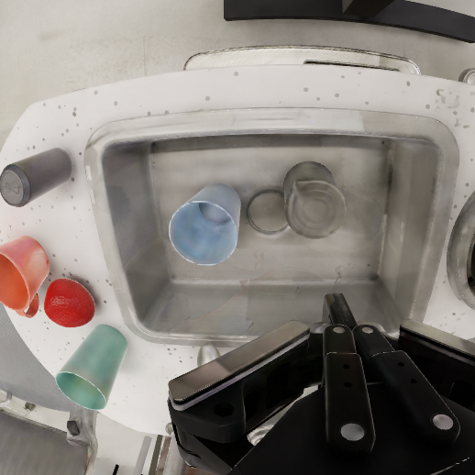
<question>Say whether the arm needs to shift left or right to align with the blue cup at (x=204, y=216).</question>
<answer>Left.</answer>
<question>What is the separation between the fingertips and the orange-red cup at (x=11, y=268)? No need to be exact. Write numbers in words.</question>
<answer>Twenty-seven centimetres.</answer>
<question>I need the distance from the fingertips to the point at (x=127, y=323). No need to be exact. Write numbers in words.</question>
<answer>Eighteen centimetres.</answer>
